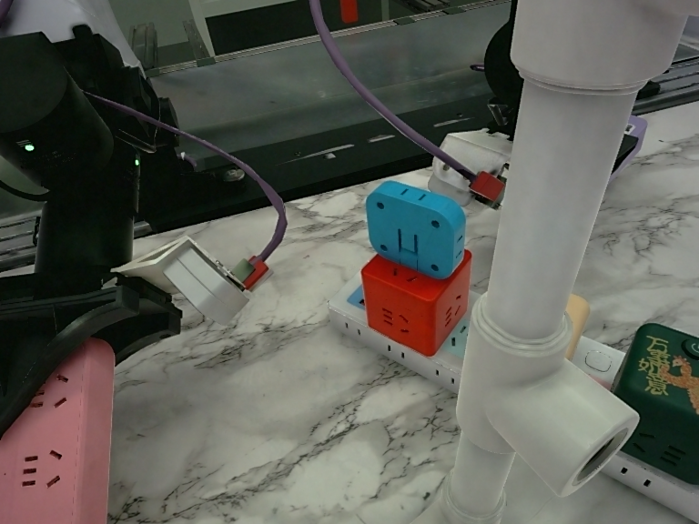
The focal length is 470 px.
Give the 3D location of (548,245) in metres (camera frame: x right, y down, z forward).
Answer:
(0.054, -0.005, 0.127)

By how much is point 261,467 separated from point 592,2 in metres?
0.320

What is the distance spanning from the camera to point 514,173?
4.87 inches

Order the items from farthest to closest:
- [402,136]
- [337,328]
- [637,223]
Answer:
1. [402,136]
2. [637,223]
3. [337,328]

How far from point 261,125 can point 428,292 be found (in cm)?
50.6

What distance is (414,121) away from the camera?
676 millimetres

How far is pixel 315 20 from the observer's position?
297 mm

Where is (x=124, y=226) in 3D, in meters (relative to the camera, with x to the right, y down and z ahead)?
(-0.154, -0.024, 0.318)

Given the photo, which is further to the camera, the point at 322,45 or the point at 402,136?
the point at 322,45

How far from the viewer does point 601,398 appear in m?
0.151

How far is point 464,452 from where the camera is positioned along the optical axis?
213 millimetres

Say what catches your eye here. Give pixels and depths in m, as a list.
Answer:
- red cube plug [388,301]: 0.326 m
- blue plug [414,223]: 0.292 m

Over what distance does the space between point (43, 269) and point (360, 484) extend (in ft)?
0.796

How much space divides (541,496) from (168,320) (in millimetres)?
268

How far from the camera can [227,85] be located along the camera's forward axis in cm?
85.9

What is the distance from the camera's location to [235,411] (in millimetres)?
356

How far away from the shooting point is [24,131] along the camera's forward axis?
23.9 centimetres

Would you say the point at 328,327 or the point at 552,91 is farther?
the point at 328,327
